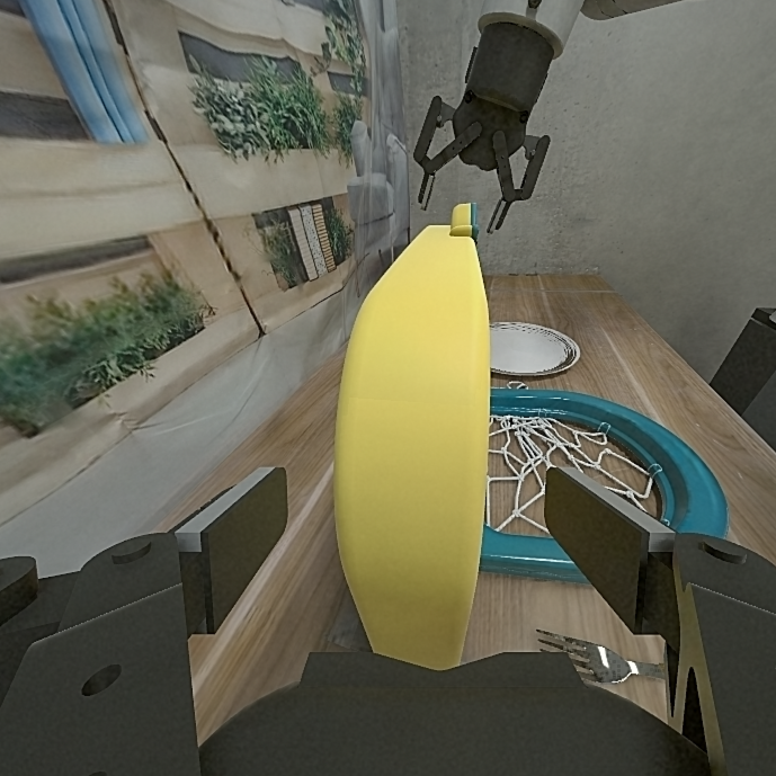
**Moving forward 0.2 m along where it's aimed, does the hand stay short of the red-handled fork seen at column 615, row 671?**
no

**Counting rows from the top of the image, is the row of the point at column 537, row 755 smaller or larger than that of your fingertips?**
The row number is larger for the point at column 537, row 755.

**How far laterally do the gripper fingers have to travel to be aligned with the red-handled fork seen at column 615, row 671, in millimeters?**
About 156 mm right, I think.

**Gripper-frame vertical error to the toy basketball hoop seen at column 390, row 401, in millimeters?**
The gripper should go 29 mm up.

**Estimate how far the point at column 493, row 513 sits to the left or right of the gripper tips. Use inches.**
Roughly 4.0 in right.

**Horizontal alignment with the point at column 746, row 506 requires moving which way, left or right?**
Right, judging by the image.

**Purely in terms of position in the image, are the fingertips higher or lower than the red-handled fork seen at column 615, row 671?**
In the image, the fingertips appear higher than the red-handled fork seen at column 615, row 671.

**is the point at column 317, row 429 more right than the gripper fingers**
no

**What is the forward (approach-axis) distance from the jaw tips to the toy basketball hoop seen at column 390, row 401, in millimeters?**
Approximately 7 mm.

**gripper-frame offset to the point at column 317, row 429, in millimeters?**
Go 147 mm left, 74 mm down and 365 mm forward.

